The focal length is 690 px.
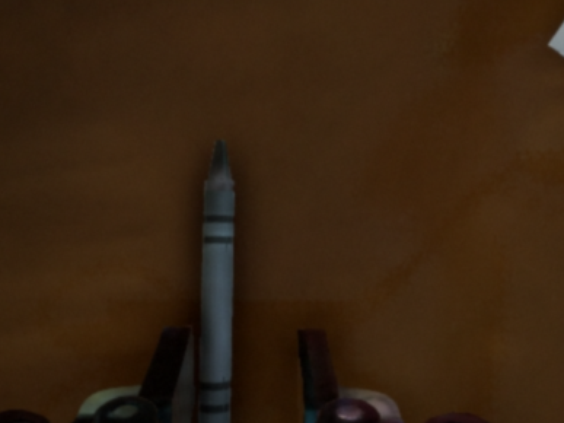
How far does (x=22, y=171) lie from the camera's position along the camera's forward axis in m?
0.191

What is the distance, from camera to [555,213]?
0.195 m

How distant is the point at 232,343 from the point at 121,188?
2.07 inches

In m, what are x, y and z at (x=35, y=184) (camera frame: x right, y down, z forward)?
(-0.069, -0.008, 0.190)

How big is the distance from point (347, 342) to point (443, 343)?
0.086ft

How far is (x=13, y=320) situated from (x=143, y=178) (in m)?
0.051

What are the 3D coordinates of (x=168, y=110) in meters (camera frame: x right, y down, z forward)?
(-0.032, -0.029, 0.195)

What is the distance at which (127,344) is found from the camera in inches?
7.25

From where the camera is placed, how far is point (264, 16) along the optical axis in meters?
0.201

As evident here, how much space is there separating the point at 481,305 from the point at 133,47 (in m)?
0.123

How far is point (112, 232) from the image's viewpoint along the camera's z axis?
0.189 meters

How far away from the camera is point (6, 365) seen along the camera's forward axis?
18.2 cm

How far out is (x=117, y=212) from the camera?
190 mm

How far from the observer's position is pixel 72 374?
182mm
